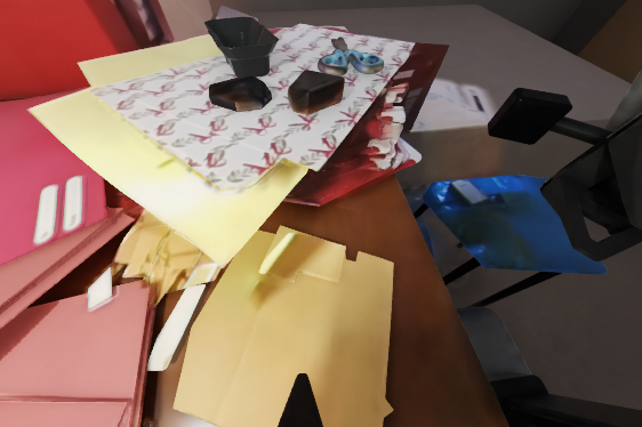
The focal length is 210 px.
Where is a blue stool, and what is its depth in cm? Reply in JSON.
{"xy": [515, 222], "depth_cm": 49.3}
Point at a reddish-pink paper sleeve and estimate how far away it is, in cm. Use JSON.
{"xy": [105, 353], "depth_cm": 13.1}
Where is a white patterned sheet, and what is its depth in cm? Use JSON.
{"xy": [277, 135], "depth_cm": 14.5}
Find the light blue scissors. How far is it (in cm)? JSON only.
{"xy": [355, 59], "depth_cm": 21.5}
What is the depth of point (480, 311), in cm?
64.7
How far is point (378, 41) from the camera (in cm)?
26.9
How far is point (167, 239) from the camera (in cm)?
17.6
